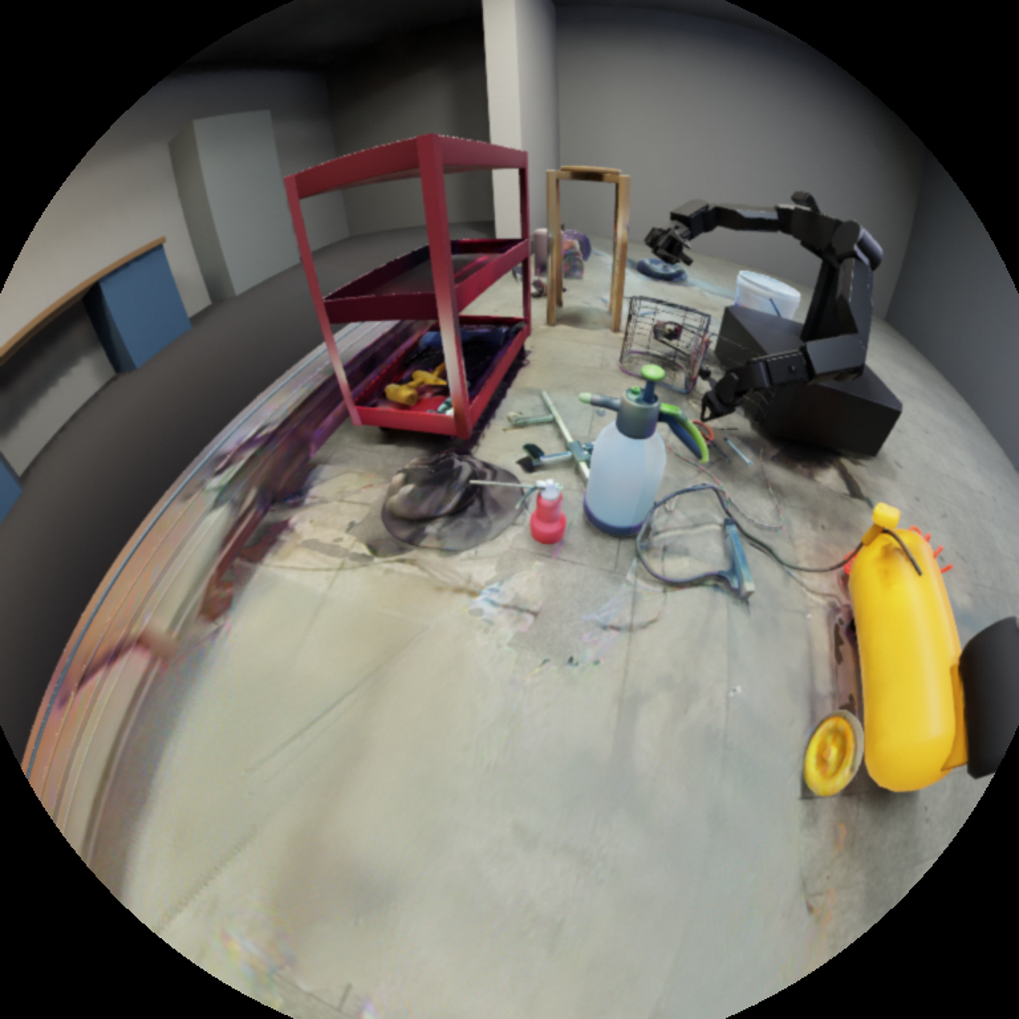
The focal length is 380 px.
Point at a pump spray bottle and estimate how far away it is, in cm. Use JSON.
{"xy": [614, 483], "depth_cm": 67.0}
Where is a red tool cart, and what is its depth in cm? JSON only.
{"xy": [446, 273], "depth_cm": 59.1}
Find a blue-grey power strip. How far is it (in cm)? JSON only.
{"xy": [738, 581], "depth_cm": 67.1}
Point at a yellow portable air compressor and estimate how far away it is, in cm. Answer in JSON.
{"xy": [921, 638], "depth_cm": 31.8}
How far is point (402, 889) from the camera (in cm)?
35.6
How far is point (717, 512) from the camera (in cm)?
81.6
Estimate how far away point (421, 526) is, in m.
0.791
